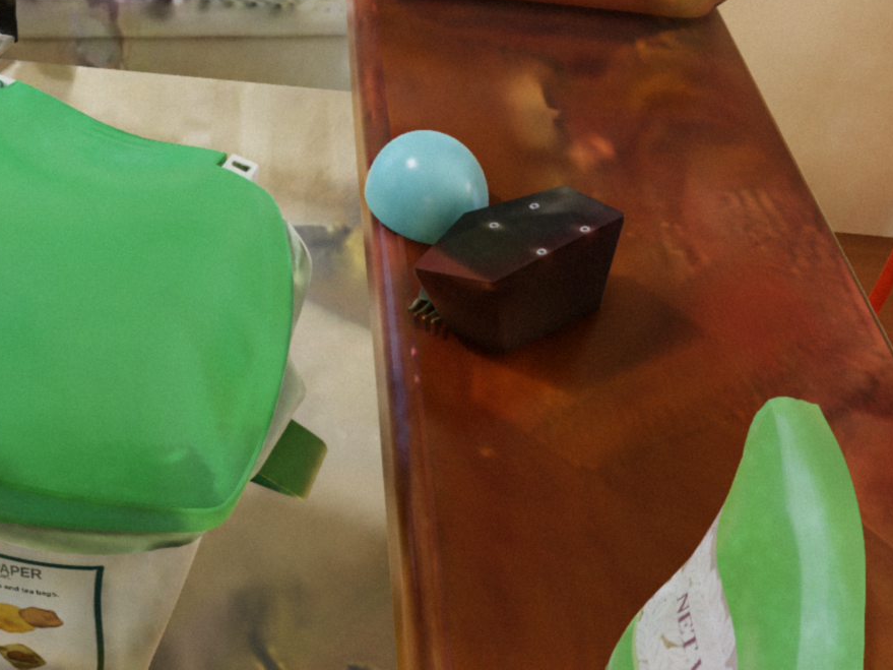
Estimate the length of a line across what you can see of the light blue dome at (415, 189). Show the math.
Real span ~ 6.3 cm
Endpoints: (376, 217), (470, 151)
Span in pixels = sqrt((470 - 376)**2 + (217 - 151)**2) = 115 px
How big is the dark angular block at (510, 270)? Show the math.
Real span ~ 10.5 cm
Endpoints: (434, 307), (623, 217)
Span in pixels = sqrt((623 - 434)**2 + (307 - 217)**2) = 209 px
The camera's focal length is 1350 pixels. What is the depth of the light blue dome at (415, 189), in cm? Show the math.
Depth = focal length * real span / span in pixels = 1350 * 6.3 / 115 = 74.0 cm
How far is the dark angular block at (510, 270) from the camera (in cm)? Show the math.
Depth = focal length * real span / span in pixels = 1350 * 10.5 / 209 = 67.8 cm
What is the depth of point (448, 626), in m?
0.55
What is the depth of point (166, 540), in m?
0.52
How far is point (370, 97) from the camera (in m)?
0.85
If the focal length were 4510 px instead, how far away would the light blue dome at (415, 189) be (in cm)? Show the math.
Depth = focal length * real span / span in pixels = 4510 * 6.3 / 115 = 247.1 cm
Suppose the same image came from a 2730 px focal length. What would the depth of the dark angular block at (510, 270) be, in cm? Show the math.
Depth = focal length * real span / span in pixels = 2730 * 10.5 / 209 = 137.2 cm
